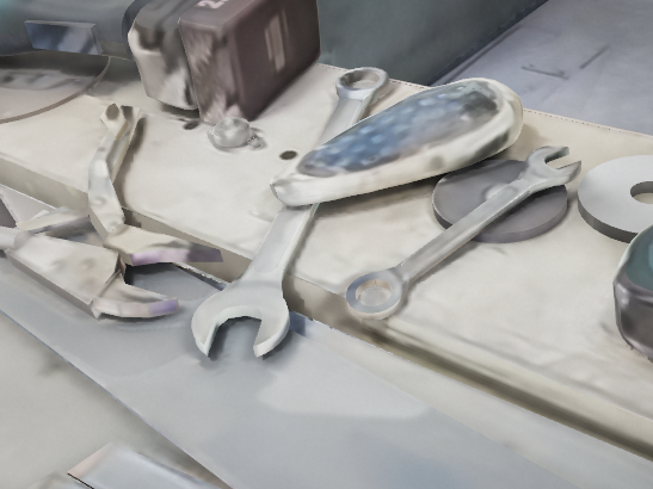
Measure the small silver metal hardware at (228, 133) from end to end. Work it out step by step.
Real span ≈ 3.2 cm
Edges: (207, 135), (254, 132)
Span in pixels = √((254 − 207)² + (135 − 132)²) = 47 px
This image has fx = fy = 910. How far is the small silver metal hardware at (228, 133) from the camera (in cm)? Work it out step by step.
Depth = focal length × real span ÷ span in pixels = 910 × 3.2 ÷ 47 = 62.0 cm
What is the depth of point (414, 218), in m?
0.504
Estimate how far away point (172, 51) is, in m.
0.609
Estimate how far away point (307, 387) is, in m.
0.415
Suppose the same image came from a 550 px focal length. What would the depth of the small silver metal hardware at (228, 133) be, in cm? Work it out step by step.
Depth = focal length × real span ÷ span in pixels = 550 × 3.2 ÷ 47 = 37.4 cm
